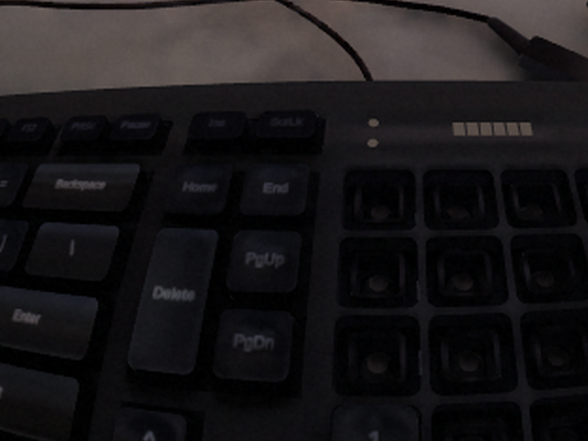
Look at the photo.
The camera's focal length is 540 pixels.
The distance between the lens and the pgup keycap at column 277, row 276 is 4.5 in.
In this photo, of the enter keycap at column 34, row 321 and the spot at column 227, row 138, the more distant one is the spot at column 227, row 138.
From where the picture was taken, the spot at column 65, row 183 is about 5.5 in away.
